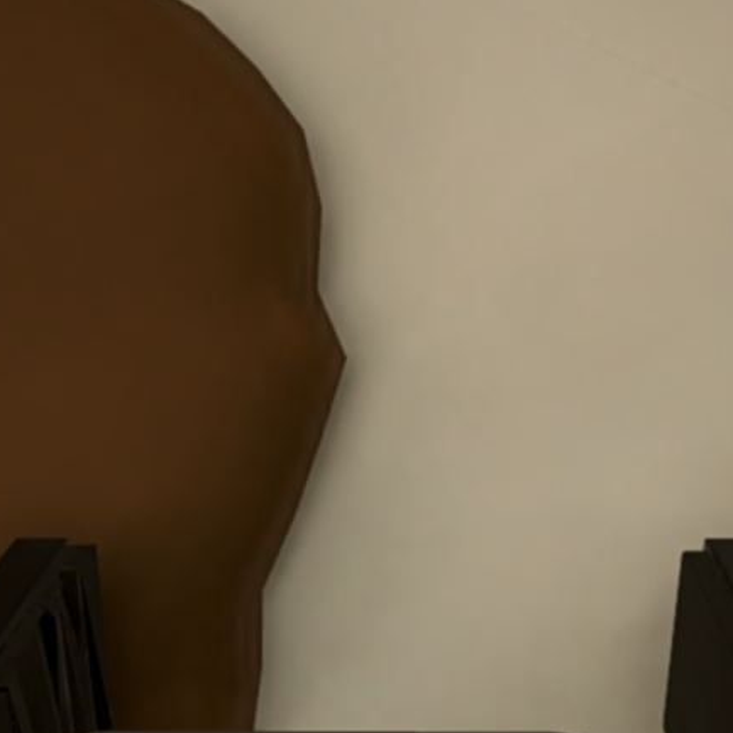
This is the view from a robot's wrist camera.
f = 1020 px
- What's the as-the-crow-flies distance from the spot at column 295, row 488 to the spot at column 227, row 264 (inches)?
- 1.5 in
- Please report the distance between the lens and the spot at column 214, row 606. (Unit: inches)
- 5.9 in
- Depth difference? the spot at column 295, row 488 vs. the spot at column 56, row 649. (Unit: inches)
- 2.0 in
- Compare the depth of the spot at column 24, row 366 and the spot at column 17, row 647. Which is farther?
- the spot at column 24, row 366
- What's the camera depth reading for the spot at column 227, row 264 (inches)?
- 5.8 in
